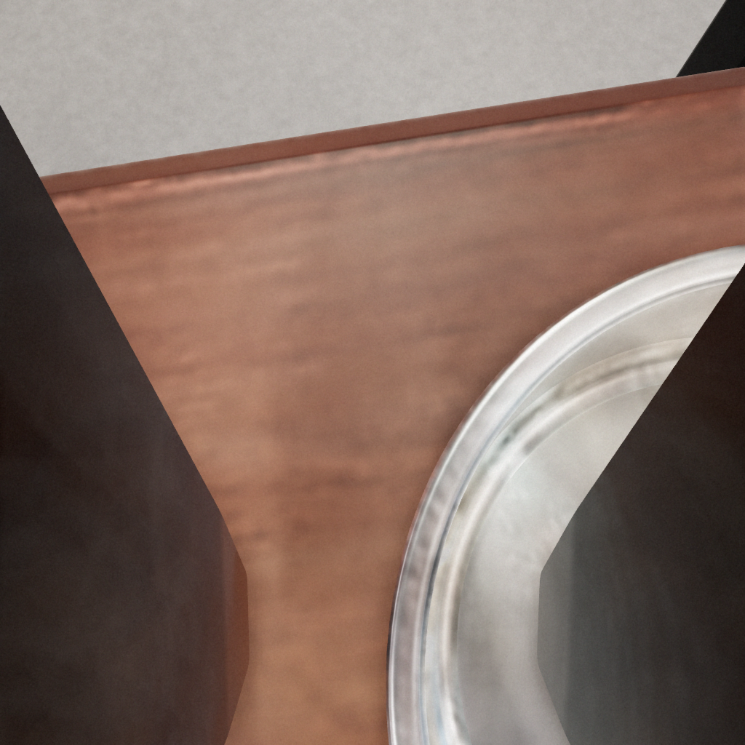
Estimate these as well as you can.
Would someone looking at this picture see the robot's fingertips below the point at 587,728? no
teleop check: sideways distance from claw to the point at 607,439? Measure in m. right 0.032 metres
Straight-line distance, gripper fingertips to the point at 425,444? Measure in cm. 2.8 centimetres
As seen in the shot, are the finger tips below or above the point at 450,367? below
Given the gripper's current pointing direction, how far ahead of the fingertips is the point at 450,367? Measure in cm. 2.9 centimetres
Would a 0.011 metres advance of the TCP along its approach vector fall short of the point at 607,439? yes
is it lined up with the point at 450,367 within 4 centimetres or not yes
